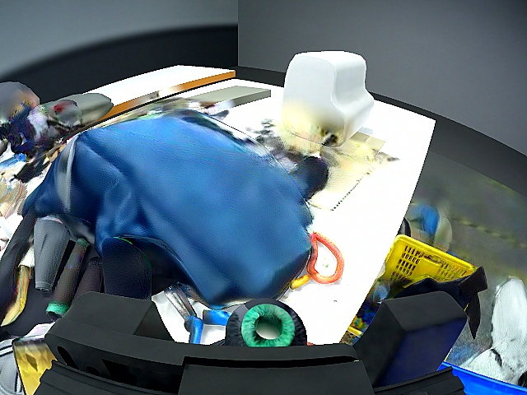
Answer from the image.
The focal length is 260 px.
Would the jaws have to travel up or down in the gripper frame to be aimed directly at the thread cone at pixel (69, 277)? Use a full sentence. In the gripper frame, pointing straight at the thread cone at pixel (69, 277) requires the gripper to move down.
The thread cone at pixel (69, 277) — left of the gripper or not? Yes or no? yes
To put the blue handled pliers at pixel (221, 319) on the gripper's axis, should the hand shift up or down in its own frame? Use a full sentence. In the gripper's own frame, the vertical direction toward the blue handled pliers at pixel (221, 319) is down.
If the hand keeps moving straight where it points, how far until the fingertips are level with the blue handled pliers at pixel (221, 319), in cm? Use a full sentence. Depth-wise, along the approach, the blue handled pliers at pixel (221, 319) lies in front of the fingers by 9.1 cm.
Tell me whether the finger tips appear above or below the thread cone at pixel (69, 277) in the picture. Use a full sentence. The finger tips appear below the thread cone at pixel (69, 277) in the picture.
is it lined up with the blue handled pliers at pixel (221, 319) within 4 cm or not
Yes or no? no
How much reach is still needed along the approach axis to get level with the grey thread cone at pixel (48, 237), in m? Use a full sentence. Moving straight along its axis, the tool tip reaches the level of the grey thread cone at pixel (48, 237) after 0.144 m.
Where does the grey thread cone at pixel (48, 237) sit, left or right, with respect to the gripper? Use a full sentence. The grey thread cone at pixel (48, 237) is positioned to the gripper's left.
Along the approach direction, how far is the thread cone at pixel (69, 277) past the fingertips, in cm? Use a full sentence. Along the gripper's pointing direction, the thread cone at pixel (69, 277) lies ahead of the fingertips by 11.1 cm.
